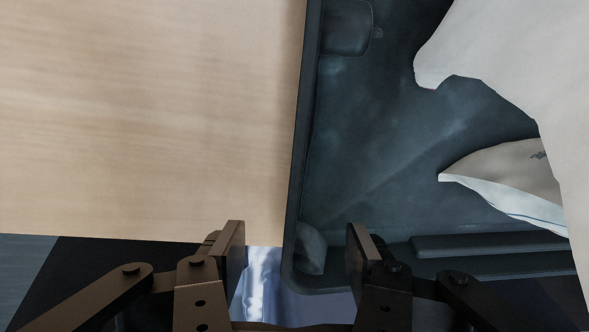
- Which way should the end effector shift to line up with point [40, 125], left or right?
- Left
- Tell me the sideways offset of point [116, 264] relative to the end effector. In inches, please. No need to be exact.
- 6 in to the left
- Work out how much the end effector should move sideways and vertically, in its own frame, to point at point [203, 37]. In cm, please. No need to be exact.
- 4 cm to the left / 9 cm up
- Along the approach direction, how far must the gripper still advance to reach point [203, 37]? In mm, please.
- Around 5 mm
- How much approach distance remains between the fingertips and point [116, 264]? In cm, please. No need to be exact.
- Around 14 cm
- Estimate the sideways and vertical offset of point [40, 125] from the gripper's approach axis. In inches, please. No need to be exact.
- 4 in to the left / 2 in up
